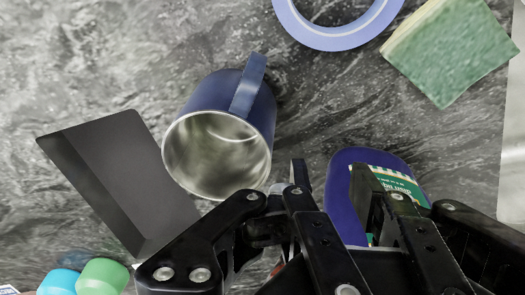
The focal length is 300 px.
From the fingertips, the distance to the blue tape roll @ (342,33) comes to one hundred thirty-six millimetres.
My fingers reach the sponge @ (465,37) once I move one hundred twenty-seven millimetres to the right, seventy-three millimetres up and one hundred fifteen millimetres forward.
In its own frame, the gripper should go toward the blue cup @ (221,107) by sixty-eight millimetres to the left and twenty-five millimetres up.
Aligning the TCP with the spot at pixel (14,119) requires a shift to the left.
